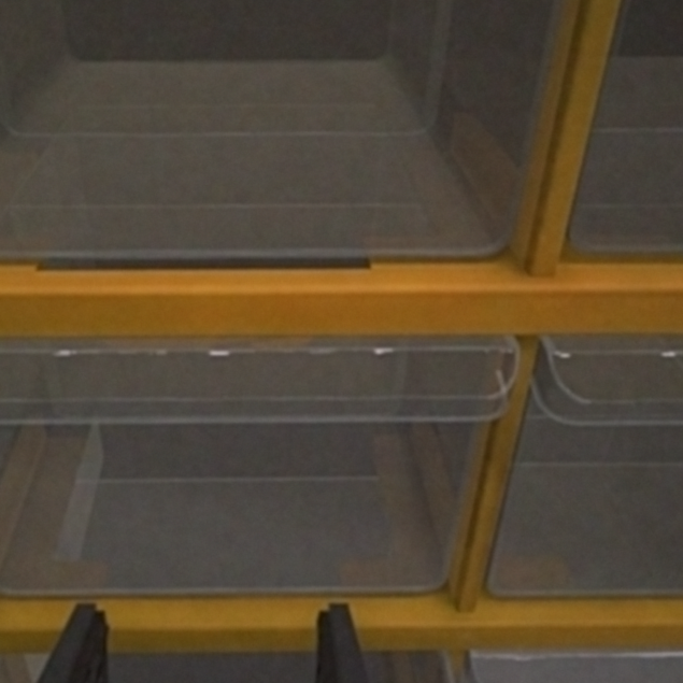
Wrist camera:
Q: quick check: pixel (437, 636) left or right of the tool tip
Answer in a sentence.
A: In the photo, pixel (437, 636) is found to the right of the gripper.
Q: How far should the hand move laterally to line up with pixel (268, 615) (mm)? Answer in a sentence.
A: The off-center distance of pixel (268, 615) from the gripper centerline is 11mm right.
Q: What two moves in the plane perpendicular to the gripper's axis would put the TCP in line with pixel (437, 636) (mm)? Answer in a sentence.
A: In the end effector's frame, pointing the fingers straight at pixel (437, 636) calls for a shift of 53mm right and 14mm down.
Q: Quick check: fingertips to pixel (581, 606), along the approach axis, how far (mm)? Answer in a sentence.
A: Projected onto the approach axis, the distance from the fingertips to pixel (581, 606) comes to 30mm.
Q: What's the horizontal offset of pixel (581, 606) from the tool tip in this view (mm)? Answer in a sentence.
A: The left-right offset of pixel (581, 606) with respect to the end effector is 89mm right.
